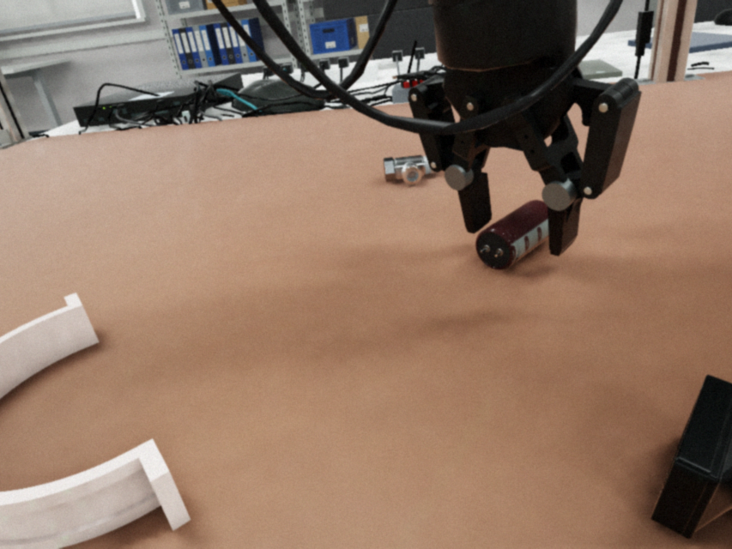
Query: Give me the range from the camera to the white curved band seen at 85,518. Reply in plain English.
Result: The white curved band seen at 85,518 sits about 203 mm away.
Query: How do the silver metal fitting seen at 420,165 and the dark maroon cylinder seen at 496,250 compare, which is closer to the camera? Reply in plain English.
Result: The dark maroon cylinder, by the look of it.
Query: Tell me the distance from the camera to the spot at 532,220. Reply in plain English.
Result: Somewhere near 352 mm.
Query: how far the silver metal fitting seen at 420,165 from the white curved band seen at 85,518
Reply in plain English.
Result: The distance is about 419 mm.
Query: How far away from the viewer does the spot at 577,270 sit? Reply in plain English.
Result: It's about 338 mm away.
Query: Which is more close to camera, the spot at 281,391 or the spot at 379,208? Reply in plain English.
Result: The spot at 281,391 sits closer.
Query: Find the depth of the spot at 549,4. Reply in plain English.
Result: I'd say 245 mm.
